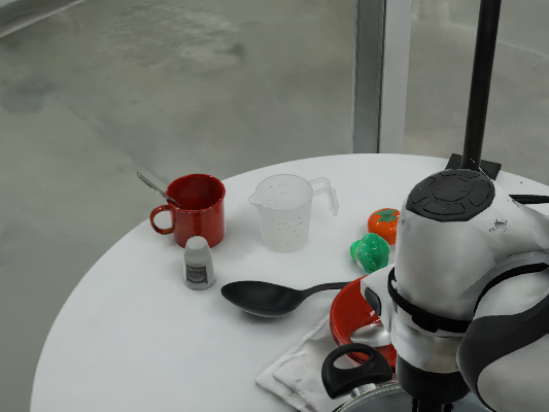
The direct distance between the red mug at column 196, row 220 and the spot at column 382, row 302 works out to 0.57 meters.
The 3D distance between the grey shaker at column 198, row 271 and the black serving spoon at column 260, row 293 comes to 0.09 meters.
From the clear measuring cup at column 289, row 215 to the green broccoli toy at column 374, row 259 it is 0.13 meters.
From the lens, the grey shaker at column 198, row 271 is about 1.47 meters away.
